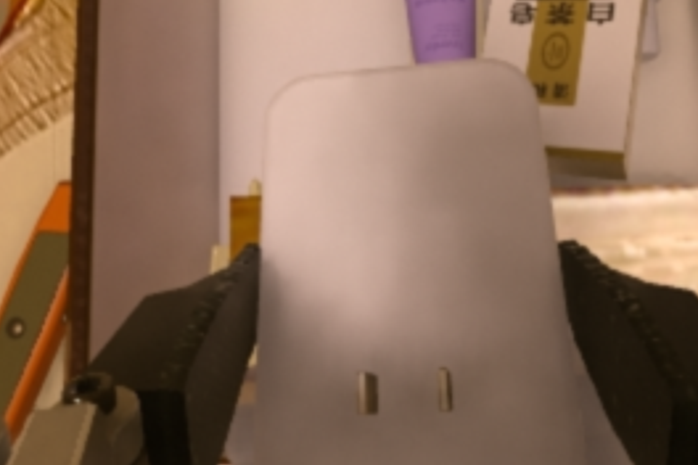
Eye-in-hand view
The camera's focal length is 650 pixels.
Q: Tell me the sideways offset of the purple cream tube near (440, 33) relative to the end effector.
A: Right by 17 mm
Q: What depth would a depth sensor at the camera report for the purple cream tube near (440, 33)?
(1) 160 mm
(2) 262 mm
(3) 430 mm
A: 2
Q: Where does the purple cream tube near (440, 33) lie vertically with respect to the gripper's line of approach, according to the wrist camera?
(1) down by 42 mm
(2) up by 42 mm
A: 2
